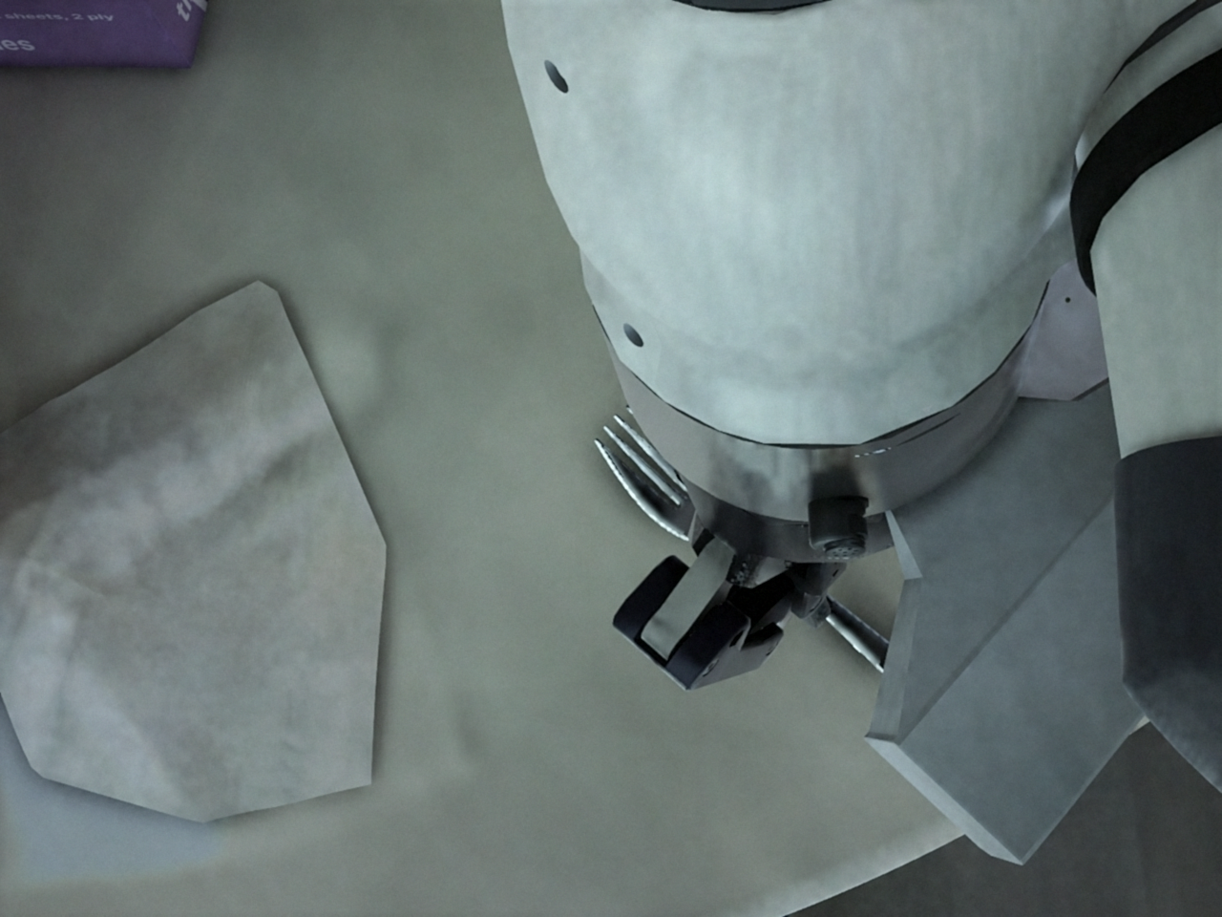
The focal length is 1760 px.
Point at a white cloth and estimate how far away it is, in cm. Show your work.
Location: (221, 693)
Opposite edges: (192, 314), (192, 820)
Span in pixels = 820 - 314 = 506 px
Actual span ≈ 18.3 cm
Depth = focal length * actual span / span in pixels = 1760 * 18.3 / 506 = 63.7 cm
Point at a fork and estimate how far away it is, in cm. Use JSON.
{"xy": [642, 492], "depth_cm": 60.5}
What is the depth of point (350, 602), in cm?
60.8
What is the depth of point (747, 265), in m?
0.245
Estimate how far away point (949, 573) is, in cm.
34.6
